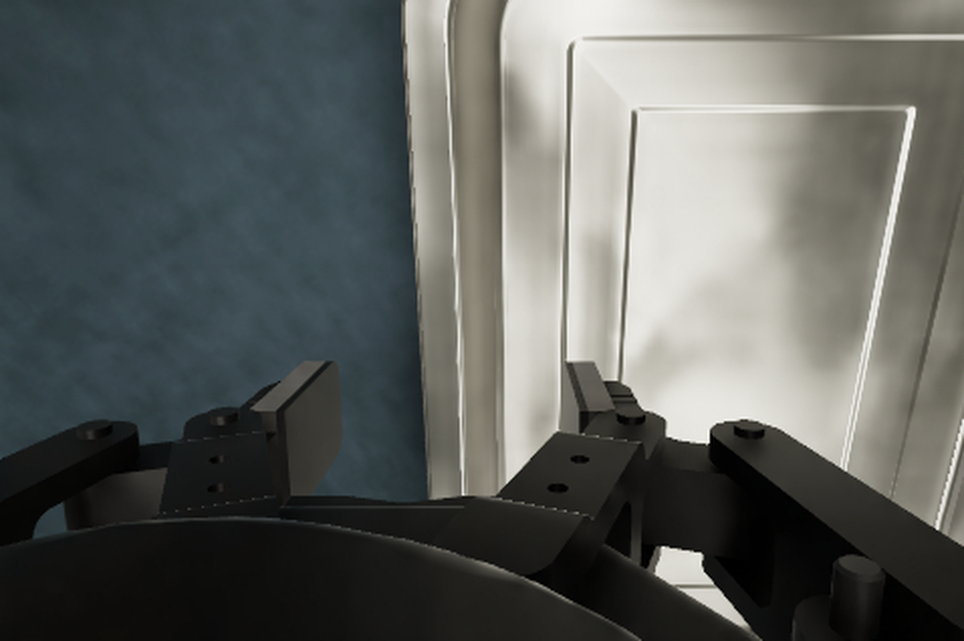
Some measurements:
Q: The gripper tips — how far from point (x=487, y=275), in inches? Roughly is fine. Number only.
A: 2
Q: How much up-down offset separates point (x=398, y=490) from the TCP's approach line in the tool frame, in inches? Roughly is fine.
A: down: 2
Q: How far to the left or right of where the gripper is pointing is point (x=398, y=490), in inches? Roughly is fine.
A: left: 1
Q: Need the left-right offset of point (x=109, y=15) wrt the fingertips. Measure in inches. Roughly is fine.
A: left: 4
Q: Is point (x=398, y=490) still farther away than 3 inches along the line the tool tip is pointing?
A: No
